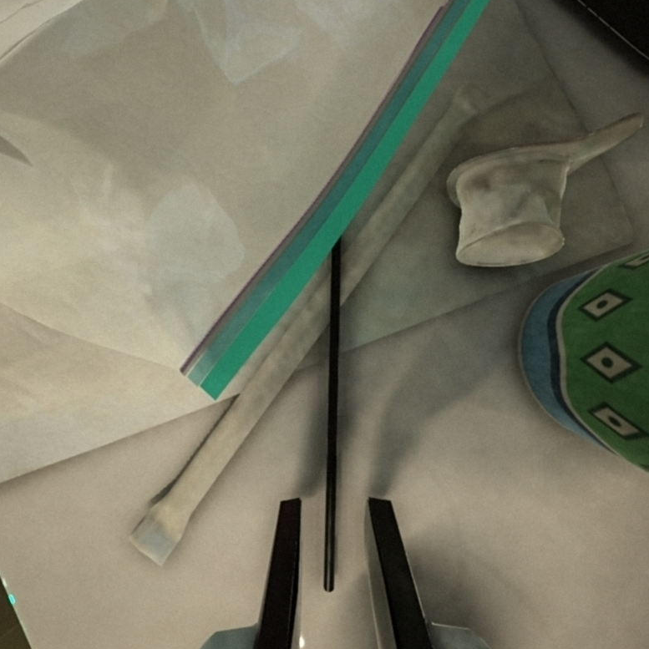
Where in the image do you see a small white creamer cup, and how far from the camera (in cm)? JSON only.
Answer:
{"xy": [496, 203], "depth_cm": 7.2}

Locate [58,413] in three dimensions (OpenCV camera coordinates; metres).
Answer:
(-0.094, 0.028, 0.096)

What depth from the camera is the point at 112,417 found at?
0.097 metres

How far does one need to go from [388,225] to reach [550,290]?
0.062m

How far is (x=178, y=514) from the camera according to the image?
0.095 metres

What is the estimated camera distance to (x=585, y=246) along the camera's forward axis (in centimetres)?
10.1

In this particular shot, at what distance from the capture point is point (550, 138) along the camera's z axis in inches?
3.88

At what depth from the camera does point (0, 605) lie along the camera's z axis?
72.5cm

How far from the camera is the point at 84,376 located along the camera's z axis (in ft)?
0.312

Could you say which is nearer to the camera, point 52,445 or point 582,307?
point 582,307

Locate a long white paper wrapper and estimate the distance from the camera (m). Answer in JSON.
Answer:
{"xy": [169, 529], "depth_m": 0.096}

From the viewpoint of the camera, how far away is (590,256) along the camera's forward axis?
0.332ft

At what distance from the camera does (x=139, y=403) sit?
0.318 feet

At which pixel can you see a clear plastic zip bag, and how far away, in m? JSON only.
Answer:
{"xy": [237, 59], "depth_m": 0.061}

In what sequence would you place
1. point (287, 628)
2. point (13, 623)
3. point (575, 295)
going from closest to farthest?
point (287, 628), point (575, 295), point (13, 623)

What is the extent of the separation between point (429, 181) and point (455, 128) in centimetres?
2.3

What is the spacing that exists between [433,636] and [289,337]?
0.075 m

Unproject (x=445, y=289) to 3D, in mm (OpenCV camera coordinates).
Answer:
(44, -16, 100)

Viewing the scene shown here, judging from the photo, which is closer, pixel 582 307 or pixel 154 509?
pixel 582 307

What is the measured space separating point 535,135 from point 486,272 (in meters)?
0.059

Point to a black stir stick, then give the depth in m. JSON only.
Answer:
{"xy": [335, 318], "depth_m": 0.092}
